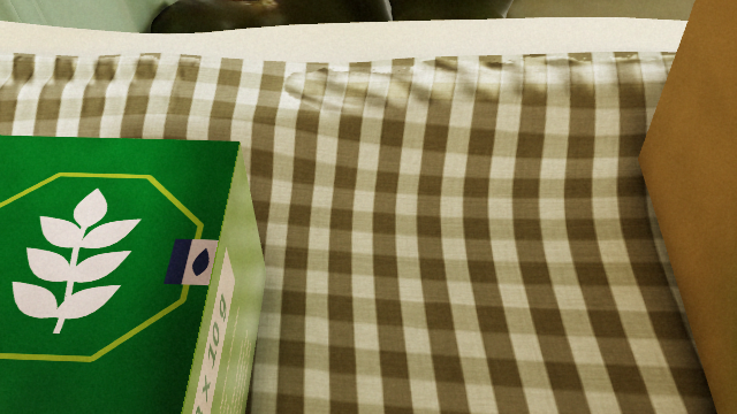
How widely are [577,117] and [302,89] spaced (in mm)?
120

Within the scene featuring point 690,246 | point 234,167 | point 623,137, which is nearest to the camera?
point 234,167

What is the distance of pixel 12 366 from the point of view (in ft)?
0.59

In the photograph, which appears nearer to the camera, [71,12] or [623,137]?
[623,137]

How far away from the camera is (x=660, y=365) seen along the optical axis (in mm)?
244

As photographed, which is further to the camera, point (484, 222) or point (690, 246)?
point (484, 222)

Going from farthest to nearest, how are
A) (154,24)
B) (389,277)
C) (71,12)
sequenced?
1. (154,24)
2. (71,12)
3. (389,277)

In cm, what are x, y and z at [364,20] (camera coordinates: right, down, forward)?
(-0.7, -34.4, 134.4)

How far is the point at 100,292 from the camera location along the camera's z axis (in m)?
0.19

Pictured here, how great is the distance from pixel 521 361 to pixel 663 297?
5.7 cm

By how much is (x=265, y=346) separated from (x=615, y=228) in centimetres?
13.9

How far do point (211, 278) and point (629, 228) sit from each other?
0.16 meters

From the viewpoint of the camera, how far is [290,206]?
302 mm

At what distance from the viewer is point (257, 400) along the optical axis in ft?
0.82

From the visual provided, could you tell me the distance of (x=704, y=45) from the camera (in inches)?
9.05

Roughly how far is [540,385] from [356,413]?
0.204 ft

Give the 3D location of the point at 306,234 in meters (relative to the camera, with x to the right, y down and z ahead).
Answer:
(-0.025, 0.011, 0.294)

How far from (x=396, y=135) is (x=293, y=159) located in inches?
1.77

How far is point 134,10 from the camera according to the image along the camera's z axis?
3.953 feet

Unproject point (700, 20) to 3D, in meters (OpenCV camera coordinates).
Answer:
(0.105, -0.059, 0.232)

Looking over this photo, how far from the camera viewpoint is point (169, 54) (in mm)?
347

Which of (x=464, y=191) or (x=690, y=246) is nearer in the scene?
(x=690, y=246)

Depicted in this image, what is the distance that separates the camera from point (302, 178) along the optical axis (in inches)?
12.14
